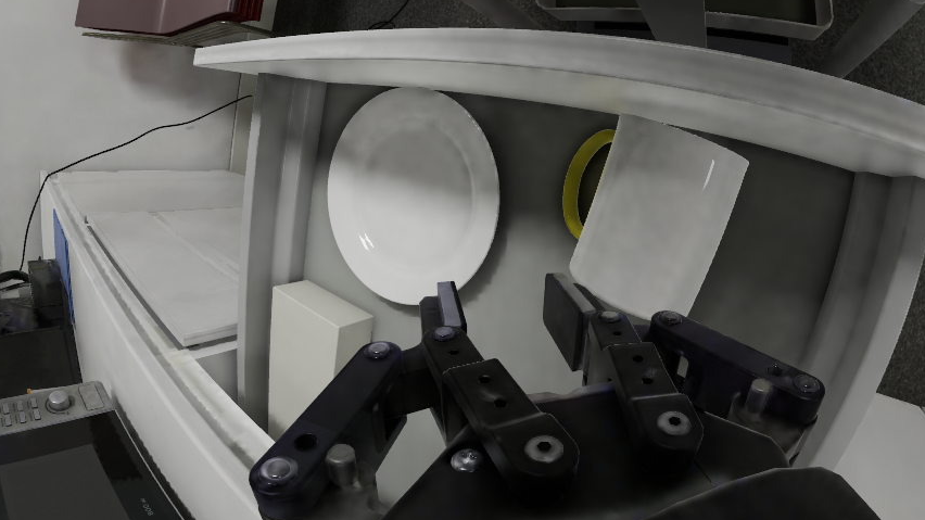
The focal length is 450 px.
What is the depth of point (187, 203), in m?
1.091
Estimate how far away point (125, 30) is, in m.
1.099
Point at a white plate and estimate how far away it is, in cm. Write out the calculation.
Position in the image: (390, 192)
Endpoints: (413, 87), (413, 304)
Size in the image = 304 - 87 = 217 px
Physical size ≈ 18.5 cm
Distance from the camera = focal length * physical size / size in the image = 450 * 18.5 / 217 = 38.4 cm
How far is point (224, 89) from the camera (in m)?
1.642
